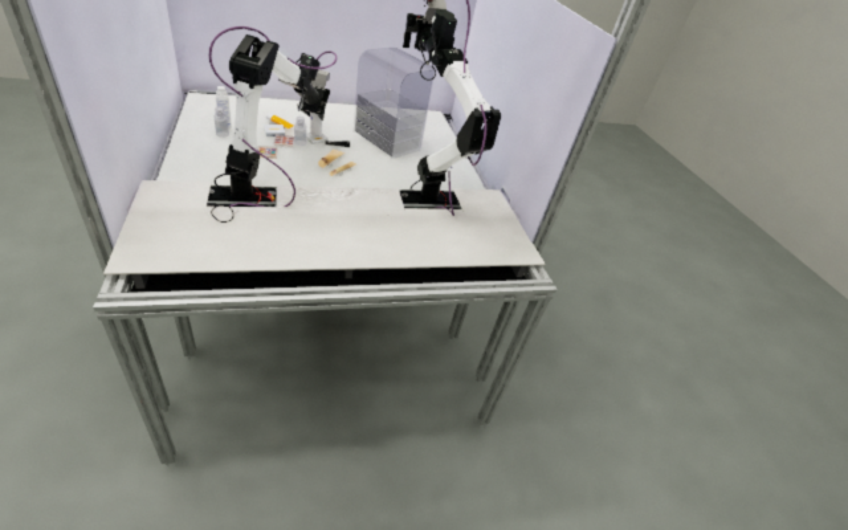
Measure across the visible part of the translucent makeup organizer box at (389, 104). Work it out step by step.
Physical size ≈ 38.7 cm
Opposite edges: (381, 150), (399, 49)
Apparent size = √((399 - 381)² + (150 - 49)²) = 103 px
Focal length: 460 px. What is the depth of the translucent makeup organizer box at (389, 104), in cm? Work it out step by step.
Depth = focal length × physical size / apparent size = 460 × 38.7 / 103 = 172.8 cm
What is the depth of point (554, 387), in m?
2.05
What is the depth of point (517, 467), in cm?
174.0
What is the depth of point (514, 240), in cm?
149.2
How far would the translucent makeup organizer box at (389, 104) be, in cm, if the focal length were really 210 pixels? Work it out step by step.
Depth = focal length × physical size / apparent size = 210 × 38.7 / 103 = 78.9 cm
